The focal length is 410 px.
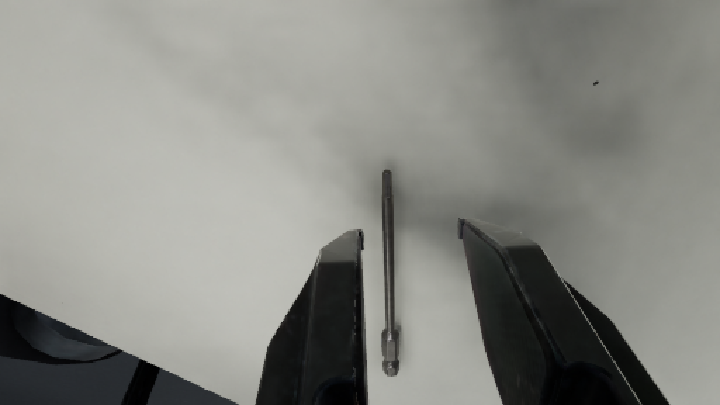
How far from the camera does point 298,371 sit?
2.46 inches

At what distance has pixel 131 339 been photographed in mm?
164

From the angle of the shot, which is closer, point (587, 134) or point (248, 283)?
point (587, 134)

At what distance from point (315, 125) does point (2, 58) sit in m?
0.075

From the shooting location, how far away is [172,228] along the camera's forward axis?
13.0 centimetres

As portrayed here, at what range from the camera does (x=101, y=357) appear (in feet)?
0.981

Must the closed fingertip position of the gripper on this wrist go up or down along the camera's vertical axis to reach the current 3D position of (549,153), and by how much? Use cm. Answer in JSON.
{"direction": "up", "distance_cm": 2.1}

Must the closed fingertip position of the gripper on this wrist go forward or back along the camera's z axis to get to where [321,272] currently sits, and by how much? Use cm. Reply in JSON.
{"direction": "back", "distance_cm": 3.3}

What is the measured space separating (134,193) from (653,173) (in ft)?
0.502

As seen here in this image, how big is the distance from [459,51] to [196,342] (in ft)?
0.477

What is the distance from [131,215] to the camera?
0.126 metres

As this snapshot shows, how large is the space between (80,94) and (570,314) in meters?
0.117

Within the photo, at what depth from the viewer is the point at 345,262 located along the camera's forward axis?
0.248ft

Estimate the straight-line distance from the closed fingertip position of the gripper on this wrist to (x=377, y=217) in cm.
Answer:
2.4

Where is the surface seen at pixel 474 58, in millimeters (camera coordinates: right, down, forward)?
(28, -35, 100)

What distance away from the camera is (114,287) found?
14.5 centimetres

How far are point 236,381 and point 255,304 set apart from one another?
0.182 feet

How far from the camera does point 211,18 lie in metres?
0.093

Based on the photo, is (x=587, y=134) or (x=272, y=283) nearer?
(x=587, y=134)

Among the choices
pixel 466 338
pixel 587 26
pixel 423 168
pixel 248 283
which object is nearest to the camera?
pixel 587 26

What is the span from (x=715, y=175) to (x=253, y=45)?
0.446 ft

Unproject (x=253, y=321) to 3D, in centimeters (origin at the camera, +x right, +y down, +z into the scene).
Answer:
(-4.1, 4.6, 15.9)

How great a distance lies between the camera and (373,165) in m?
0.117

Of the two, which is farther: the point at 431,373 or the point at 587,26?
the point at 431,373

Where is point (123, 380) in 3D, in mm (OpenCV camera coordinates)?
(-910, 683, 1586)

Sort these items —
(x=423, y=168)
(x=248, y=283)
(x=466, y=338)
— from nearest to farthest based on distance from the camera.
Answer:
(x=423, y=168)
(x=248, y=283)
(x=466, y=338)

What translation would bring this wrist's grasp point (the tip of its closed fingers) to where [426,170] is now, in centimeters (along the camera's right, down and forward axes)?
(0.7, -1.7, 1.3)
